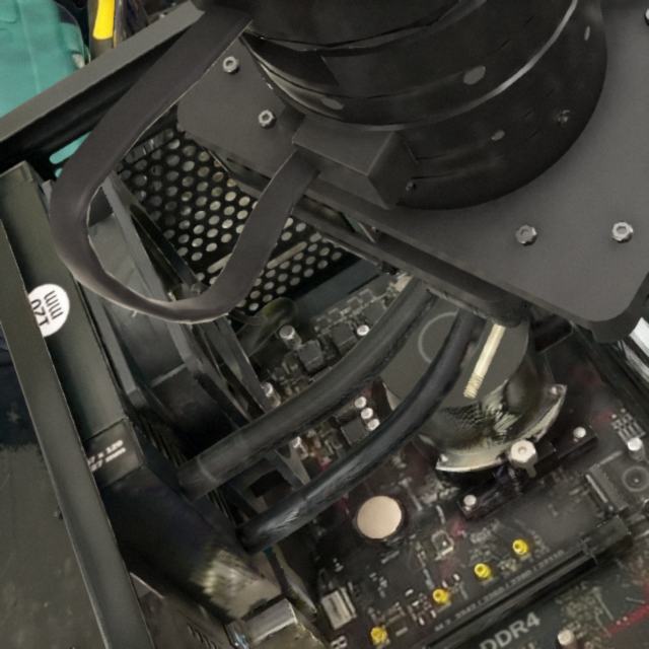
<question>How far into the scene is the long silver screw located at (489,346), counting from the camera in m? A rough figure will do.</question>
<answer>Roughly 0.29 m.</answer>
<question>How far into the scene is the point at (264,347), counting from the camera in m? A rough figure will do.</question>
<answer>Roughly 0.58 m.</answer>
<question>How far into the scene is the point at (100,583), counting from the camera in m? A rough figure will do.</question>
<answer>Roughly 0.31 m.</answer>
<question>How far into the scene is the point at (580,275), counting from the camera in m? A rough figure will do.</question>
<answer>Roughly 0.19 m.</answer>
<question>How far into the scene is the point at (471,60), counting from the camera in m? A rough figure will do.</question>
<answer>Roughly 0.16 m.</answer>
<question>How far into the scene is the point at (262,161), counting from the camera in m? A rough figure will do.</question>
<answer>Roughly 0.22 m.</answer>
<question>does the point at (234,206) exceed 1 m in distance from the camera
True or false?</question>
<answer>False.</answer>
